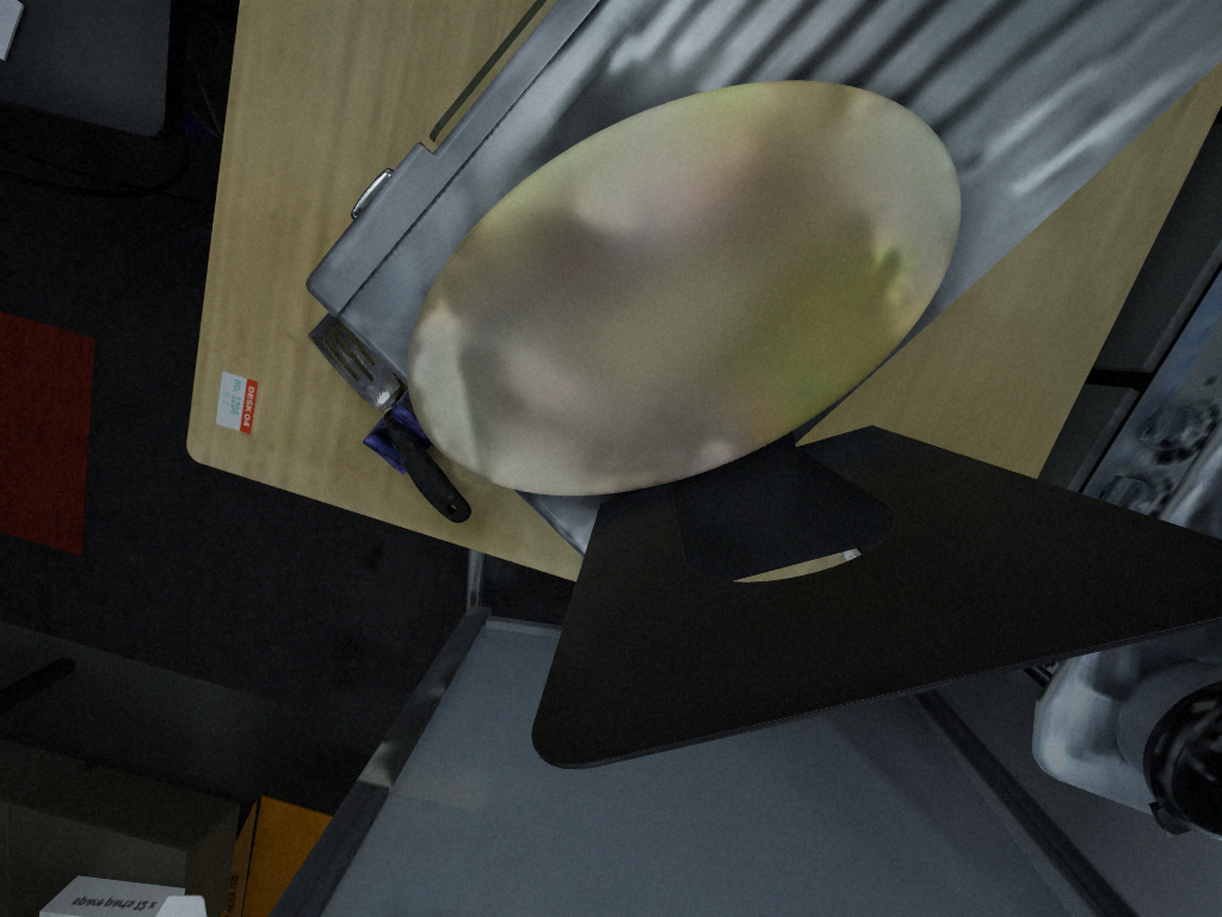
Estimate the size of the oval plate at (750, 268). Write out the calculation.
Real size: about 21.2 cm
Edges: (417, 420), (949, 154)
Size in the image = sqrt((949 - 417)^2 + (420 - 154)^2) = 595 px
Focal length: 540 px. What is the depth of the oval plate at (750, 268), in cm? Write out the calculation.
Depth = focal length * real size / size in the image = 540 * 21.2 / 595 = 19.2 cm
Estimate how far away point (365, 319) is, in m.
0.23
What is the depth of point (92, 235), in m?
1.32
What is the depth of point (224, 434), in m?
0.52
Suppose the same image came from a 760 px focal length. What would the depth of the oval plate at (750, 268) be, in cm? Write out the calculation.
Depth = focal length * real size / size in the image = 760 * 21.2 / 595 = 27.1 cm
